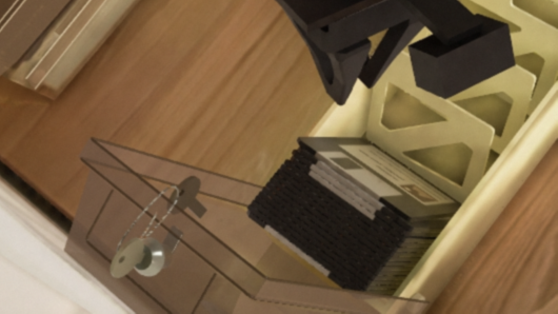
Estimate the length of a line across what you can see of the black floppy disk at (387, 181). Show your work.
True size: about 9.4 cm
Edge pixels: (322, 137), (442, 218)
Apparent size = sqrt((442 - 322)^2 + (218 - 137)^2) = 145 px
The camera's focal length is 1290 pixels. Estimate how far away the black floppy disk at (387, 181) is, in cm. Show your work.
Depth = focal length * true size / apparent size = 1290 * 9.4 / 145 = 83.6 cm
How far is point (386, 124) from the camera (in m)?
0.889
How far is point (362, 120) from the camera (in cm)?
87.9
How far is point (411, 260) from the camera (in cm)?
78.7
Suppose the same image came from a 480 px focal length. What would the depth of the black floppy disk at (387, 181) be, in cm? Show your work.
Depth = focal length * true size / apparent size = 480 * 9.4 / 145 = 31.1 cm
